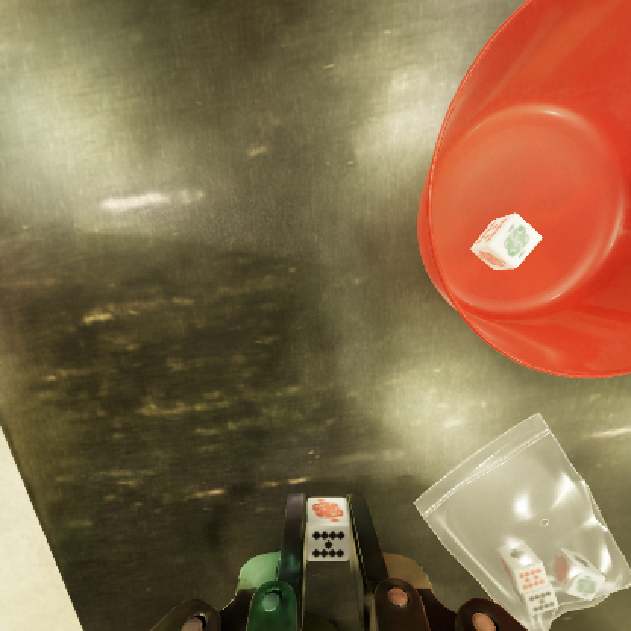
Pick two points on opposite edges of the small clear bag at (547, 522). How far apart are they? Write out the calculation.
Physical span ≈ 7.3 cm
Endpoints: (471, 573), (591, 494)
Span in the image = √((591 - 471)² + (573 - 494)²) = 144 px
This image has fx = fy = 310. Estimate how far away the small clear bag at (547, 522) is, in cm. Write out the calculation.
Distance = focal length · physical span / span in the image = 310 · 7.3 / 144 = 15.7 cm
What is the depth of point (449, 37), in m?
0.13
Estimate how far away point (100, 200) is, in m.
0.14
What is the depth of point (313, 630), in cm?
17.6
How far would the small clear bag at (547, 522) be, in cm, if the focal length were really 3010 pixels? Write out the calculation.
Distance = focal length · physical span / span in the image = 3010 · 7.3 / 144 = 152.6 cm
